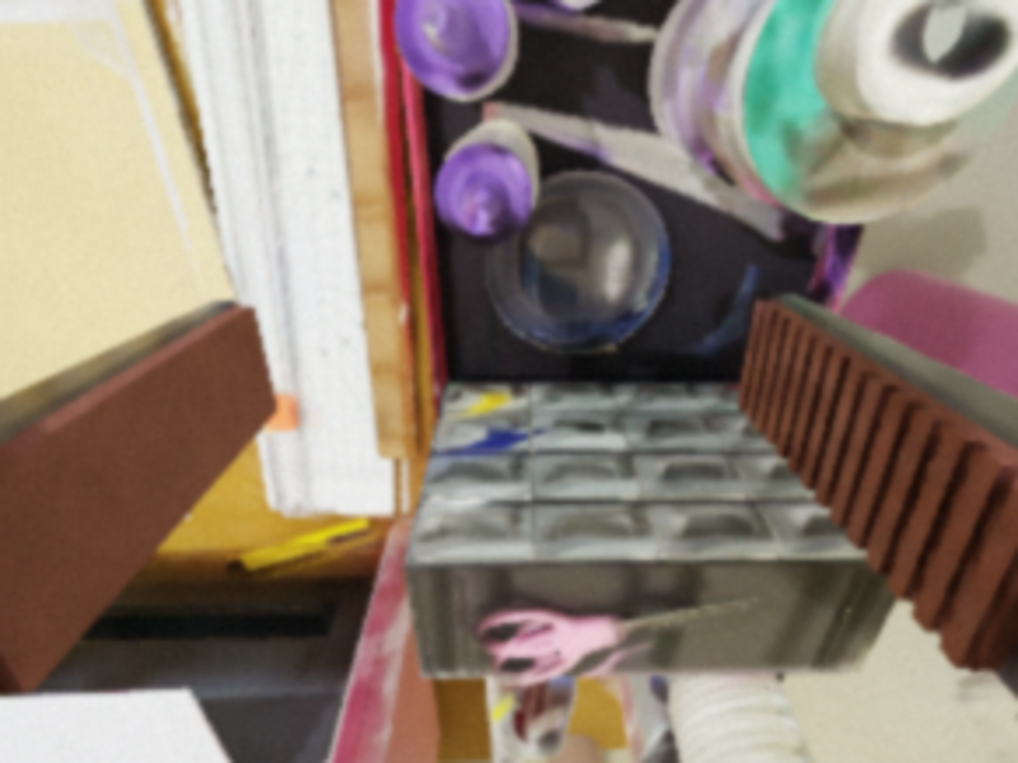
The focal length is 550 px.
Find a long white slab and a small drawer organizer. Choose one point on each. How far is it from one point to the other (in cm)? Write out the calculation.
Long white slab: at (306, 208), depth ~ 29.2 cm
Small drawer organizer: at (533, 467), depth ~ 27.3 cm
Difference in the image plane ~ 18.2 cm
Depth difference = 29.2 - 27.3 = 1.9 cm
Distance = sqrt(difference in the image plane**2 + depth difference**2) = sqrt(18.2**2 + 1.9**2) = 18.3 cm
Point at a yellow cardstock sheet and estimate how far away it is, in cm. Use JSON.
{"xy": [33, 103], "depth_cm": 26.2}
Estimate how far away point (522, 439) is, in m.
0.286
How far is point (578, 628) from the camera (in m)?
0.225
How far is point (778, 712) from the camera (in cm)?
32.1
